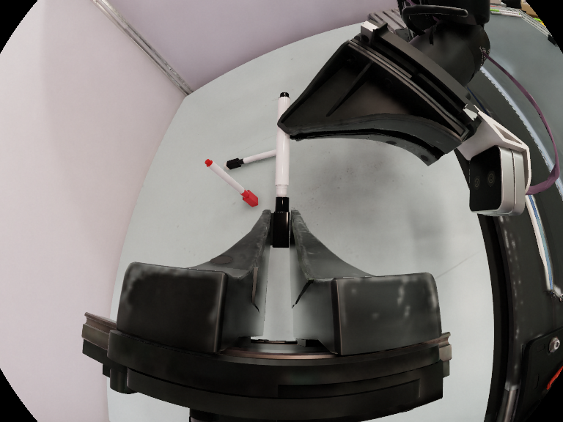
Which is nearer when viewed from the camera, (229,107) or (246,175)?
(246,175)

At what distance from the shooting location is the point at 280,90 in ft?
1.413

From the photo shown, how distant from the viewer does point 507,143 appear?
80 millimetres

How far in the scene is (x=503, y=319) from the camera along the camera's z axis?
0.410 ft

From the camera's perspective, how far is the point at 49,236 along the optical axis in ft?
0.999

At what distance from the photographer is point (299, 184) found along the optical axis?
11.77 inches

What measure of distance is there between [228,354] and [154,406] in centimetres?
43.9

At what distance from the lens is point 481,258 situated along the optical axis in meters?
0.156

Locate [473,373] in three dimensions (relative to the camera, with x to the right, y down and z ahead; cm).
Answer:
(18.2, 15.4, 11.2)

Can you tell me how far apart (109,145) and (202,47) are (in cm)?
46.4

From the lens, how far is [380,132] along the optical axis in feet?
0.451

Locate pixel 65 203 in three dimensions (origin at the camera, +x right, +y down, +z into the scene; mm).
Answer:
(-517, -18, 353)

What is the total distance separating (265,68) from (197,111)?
23.9 cm

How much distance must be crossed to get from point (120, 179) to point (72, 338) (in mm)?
448

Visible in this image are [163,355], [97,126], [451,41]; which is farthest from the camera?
[97,126]

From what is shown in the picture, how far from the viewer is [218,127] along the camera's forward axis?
47.4cm

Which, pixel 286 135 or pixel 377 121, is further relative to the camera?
pixel 286 135
